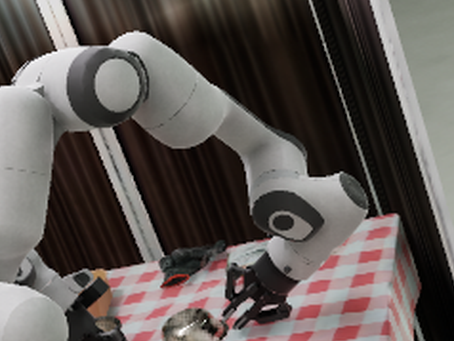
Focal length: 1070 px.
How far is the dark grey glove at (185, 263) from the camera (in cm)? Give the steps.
Real size ≈ 13.3 cm
Opposite edges: (164, 274), (224, 244)
Size in pixels = √((224 − 164)² + (274 − 244)²) = 67 px
Distance = focal length × real size ÷ size in pixels = 1070 × 13.3 ÷ 67 = 212.4 cm
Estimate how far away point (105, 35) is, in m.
2.169
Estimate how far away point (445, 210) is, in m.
1.818
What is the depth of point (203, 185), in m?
2.298
